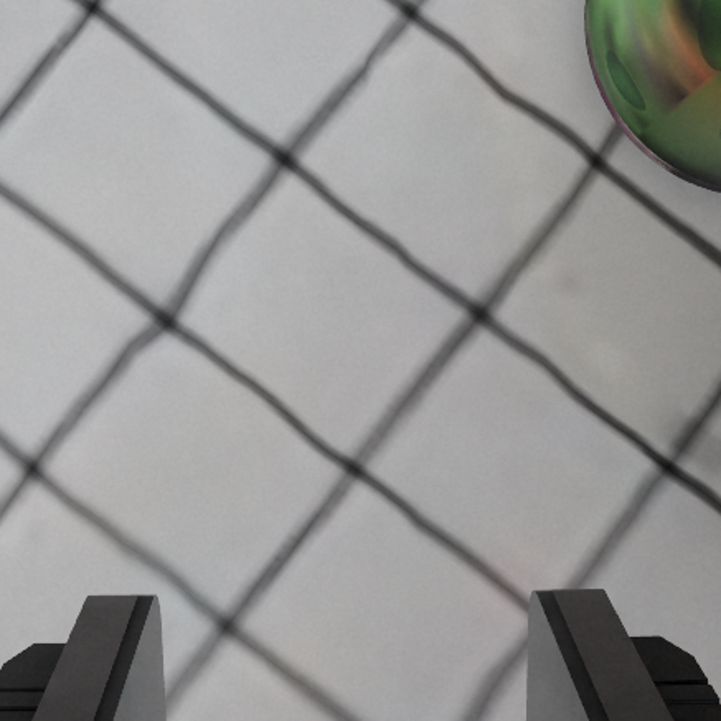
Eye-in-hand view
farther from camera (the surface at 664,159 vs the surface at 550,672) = The surface at 664,159
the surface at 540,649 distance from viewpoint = 15 centimeters
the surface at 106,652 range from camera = 14 centimeters
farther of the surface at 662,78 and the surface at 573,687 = The surface at 662,78
